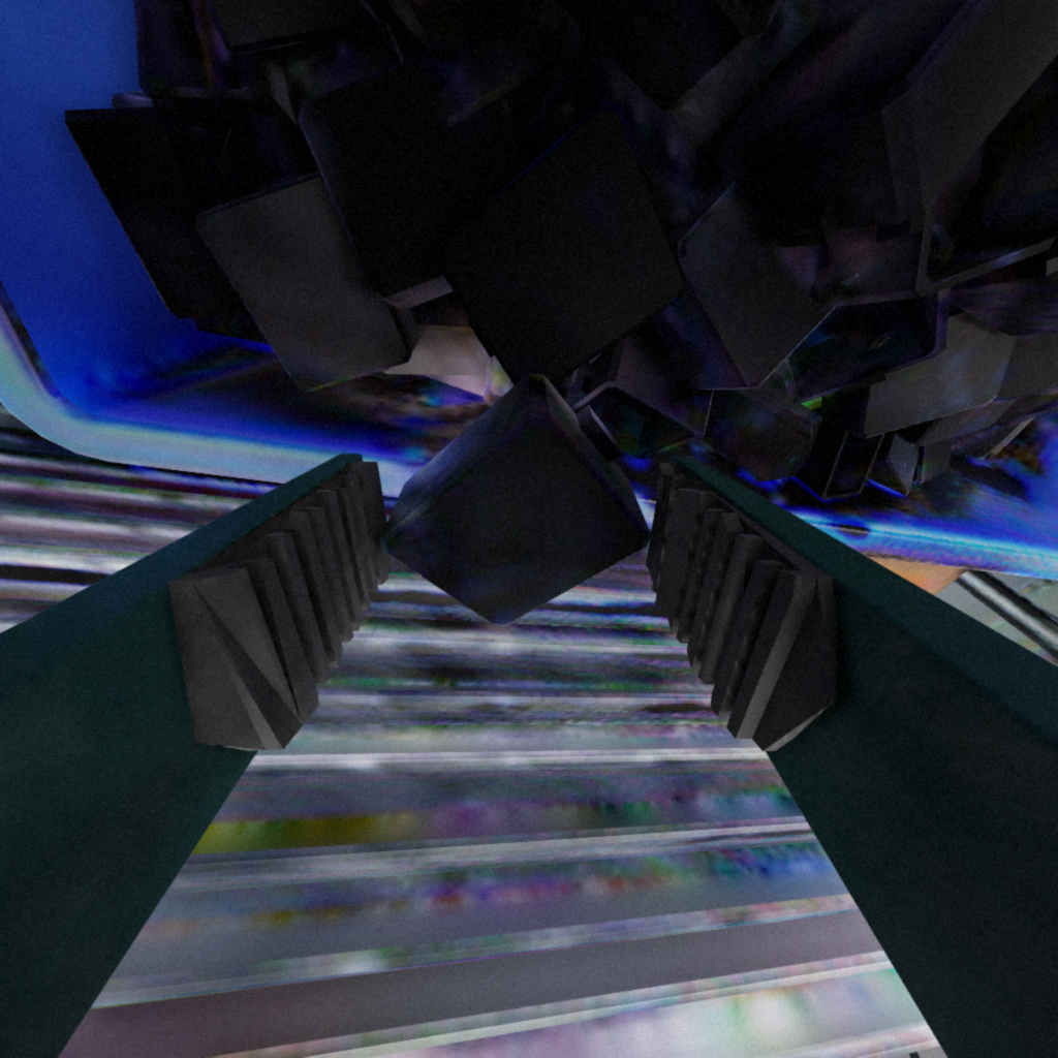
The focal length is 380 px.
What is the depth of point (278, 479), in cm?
12.8
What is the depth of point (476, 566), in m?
0.073
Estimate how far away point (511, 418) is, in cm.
6.0
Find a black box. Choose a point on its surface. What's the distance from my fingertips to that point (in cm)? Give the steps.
Where the fingertips would meet: at (516, 513), depth ≈ 7.9 cm
Black box: at (542, 471), depth ≈ 6.0 cm
Forward = object depth - fingertip depth = 6.0 - 7.9 = -1.9 cm
Right of the fingertips ≈ 0.5 cm
Down from the fingertips ≈ -0.6 cm
Straight-line distance = √(forward² + right² + down²) = √((-1.9)² + 0.5² + (-0.6)²) = 2.1 cm
